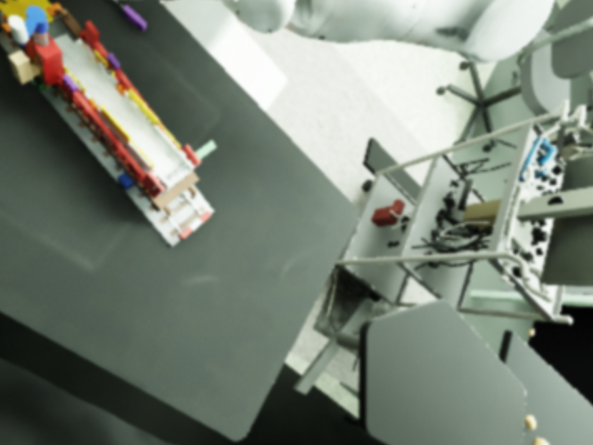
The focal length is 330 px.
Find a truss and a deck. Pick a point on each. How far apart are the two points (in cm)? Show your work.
Truss: pixel (89, 30), depth ~ 47.4 cm
Deck: pixel (82, 57), depth ~ 50.5 cm
Offset across the image ~ 3.2 cm
Depth offset = 50.5 - 47.4 = 3.1 cm
Distance = sqrt(offset across the image**2 + depth offset**2) = sqrt(3.2**2 + 3.1**2) = 4.5 cm
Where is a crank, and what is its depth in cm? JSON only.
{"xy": [34, 20], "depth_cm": 37.6}
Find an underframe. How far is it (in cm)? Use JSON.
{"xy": [169, 197], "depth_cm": 55.4}
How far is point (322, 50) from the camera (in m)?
1.714
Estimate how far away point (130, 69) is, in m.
0.598
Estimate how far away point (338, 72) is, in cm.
176.0
